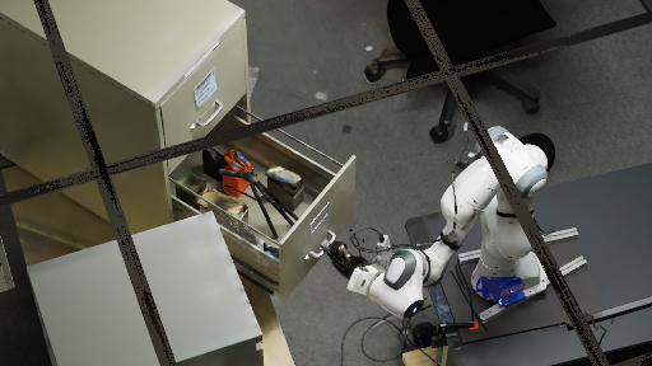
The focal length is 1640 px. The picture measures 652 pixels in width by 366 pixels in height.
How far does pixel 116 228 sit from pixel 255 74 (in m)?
3.77

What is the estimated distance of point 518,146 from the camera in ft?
14.07

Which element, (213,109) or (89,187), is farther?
(89,187)

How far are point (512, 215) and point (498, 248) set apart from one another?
0.393ft

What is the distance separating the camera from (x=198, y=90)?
4294 mm

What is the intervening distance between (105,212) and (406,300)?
1.01 m

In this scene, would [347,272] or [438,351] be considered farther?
[438,351]

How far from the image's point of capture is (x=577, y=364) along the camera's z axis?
5357 mm

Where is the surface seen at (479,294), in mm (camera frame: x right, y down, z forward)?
(455, 330, 4849)

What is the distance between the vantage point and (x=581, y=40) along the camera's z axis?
281.0 cm

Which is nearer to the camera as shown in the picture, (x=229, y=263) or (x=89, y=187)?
(x=229, y=263)

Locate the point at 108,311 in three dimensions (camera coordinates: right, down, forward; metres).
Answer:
(-0.515, 0.307, 3.883)

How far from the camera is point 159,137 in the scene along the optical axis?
4249 millimetres

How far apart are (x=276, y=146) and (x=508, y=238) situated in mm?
707

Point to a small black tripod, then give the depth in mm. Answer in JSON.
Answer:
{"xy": [248, 176], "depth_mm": 4500}

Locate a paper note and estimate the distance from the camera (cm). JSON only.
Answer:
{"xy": [203, 95], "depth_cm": 433.0}

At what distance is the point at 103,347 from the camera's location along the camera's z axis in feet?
12.56

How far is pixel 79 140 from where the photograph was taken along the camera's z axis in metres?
4.56

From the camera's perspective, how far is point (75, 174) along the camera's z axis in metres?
2.64
